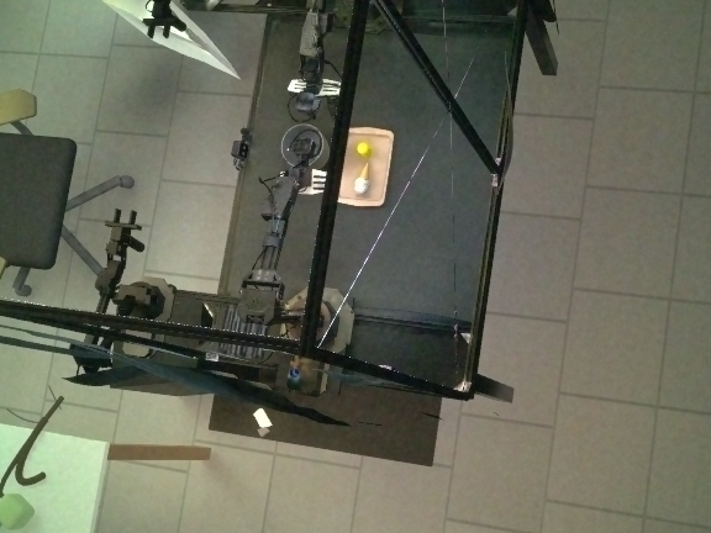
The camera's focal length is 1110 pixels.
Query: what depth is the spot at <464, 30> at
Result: 10.1 feet
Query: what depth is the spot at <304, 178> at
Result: 9.1 feet
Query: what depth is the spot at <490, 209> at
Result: 9.7 feet
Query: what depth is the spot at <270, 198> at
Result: 8.9 feet
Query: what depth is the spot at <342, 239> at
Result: 10.1 feet
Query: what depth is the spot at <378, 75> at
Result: 10.3 feet
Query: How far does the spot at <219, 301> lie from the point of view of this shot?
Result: 10.3 feet
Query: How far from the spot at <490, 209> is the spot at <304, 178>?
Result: 1.7 feet
